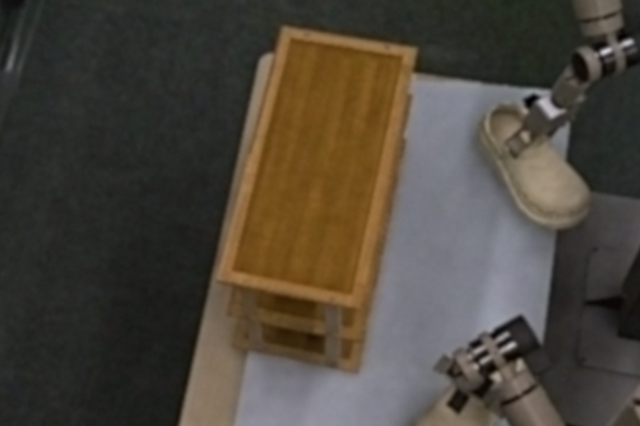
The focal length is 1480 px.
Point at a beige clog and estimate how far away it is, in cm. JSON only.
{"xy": [543, 170], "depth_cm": 261.0}
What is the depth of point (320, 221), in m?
2.332
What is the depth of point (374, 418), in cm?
256.7
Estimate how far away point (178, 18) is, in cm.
368.3
